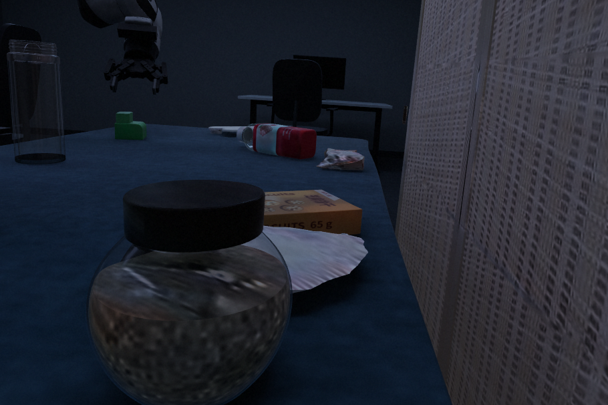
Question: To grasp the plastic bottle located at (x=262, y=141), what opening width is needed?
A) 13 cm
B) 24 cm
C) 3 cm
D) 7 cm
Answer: D

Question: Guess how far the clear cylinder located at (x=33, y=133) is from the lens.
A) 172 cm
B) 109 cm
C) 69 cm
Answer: C

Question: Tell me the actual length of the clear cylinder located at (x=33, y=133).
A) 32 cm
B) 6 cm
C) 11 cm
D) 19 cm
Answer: D

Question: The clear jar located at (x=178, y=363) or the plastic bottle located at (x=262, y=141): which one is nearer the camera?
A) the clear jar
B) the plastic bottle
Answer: A

